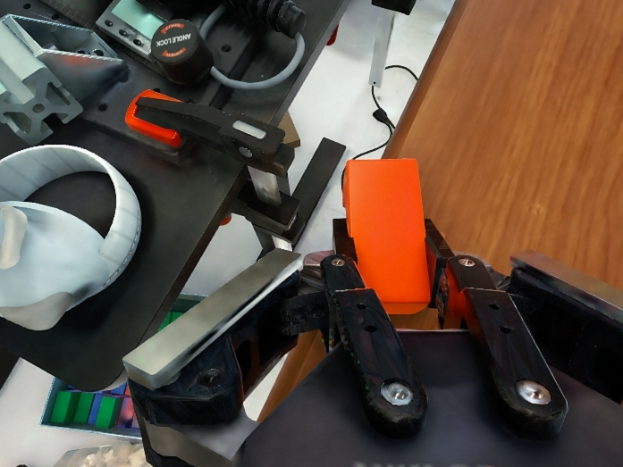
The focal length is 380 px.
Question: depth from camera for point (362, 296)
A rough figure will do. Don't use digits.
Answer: Ten centimetres

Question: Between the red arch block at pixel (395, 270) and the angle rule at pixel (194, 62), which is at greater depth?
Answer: The angle rule

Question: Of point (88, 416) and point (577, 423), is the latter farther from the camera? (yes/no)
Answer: No

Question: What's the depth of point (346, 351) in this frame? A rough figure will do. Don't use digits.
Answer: Nine centimetres

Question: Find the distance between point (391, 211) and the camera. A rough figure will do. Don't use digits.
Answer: Fifteen centimetres

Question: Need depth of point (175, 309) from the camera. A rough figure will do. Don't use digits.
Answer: Ninety-two centimetres

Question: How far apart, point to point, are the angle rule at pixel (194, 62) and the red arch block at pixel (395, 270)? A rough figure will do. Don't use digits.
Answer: Nineteen centimetres

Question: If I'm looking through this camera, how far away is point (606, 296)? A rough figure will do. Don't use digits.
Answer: Ten centimetres

